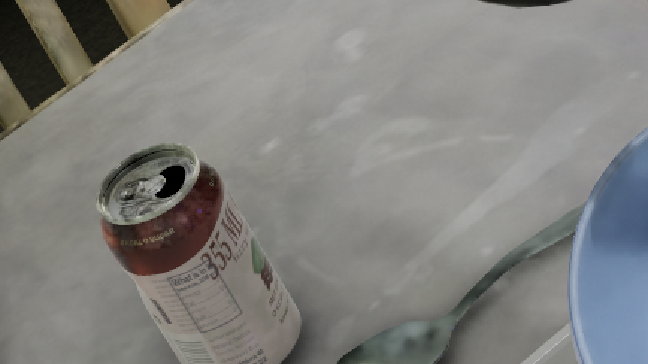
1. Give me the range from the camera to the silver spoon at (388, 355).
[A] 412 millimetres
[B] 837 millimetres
[B] 837 millimetres
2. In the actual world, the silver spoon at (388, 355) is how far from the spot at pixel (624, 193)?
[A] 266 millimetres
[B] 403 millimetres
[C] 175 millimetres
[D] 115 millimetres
[A] 266 millimetres
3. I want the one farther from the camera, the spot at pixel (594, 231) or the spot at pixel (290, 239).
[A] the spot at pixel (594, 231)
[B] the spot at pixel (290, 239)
[B] the spot at pixel (290, 239)
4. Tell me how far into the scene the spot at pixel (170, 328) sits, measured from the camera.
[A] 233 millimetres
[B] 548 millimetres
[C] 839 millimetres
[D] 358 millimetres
[C] 839 millimetres
